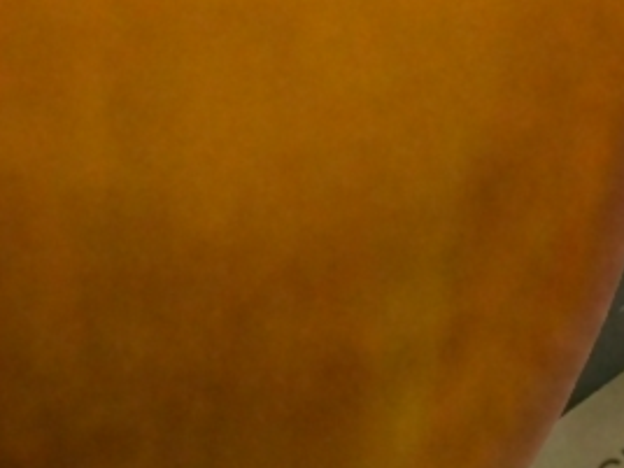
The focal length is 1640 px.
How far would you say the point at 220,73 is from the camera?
0.256 feet

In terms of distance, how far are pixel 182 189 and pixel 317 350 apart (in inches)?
0.55

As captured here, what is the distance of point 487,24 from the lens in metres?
0.083

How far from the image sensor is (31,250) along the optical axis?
0.085 metres

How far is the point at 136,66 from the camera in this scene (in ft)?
0.255

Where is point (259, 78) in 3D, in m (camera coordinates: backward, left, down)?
(-0.079, 0.003, -0.008)

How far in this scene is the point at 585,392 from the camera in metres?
0.258

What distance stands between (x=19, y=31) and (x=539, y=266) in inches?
1.41

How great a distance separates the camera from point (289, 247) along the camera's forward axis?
0.085 m

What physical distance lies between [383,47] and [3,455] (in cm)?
3.7

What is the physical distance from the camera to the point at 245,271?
8.5 centimetres

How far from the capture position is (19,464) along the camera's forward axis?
10.0cm

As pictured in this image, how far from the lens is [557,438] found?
0.849 ft

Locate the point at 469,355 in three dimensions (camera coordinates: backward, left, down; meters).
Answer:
(-0.098, -0.009, 0.007)

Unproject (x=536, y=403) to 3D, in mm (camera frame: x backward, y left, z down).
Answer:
(-111, -15, 11)
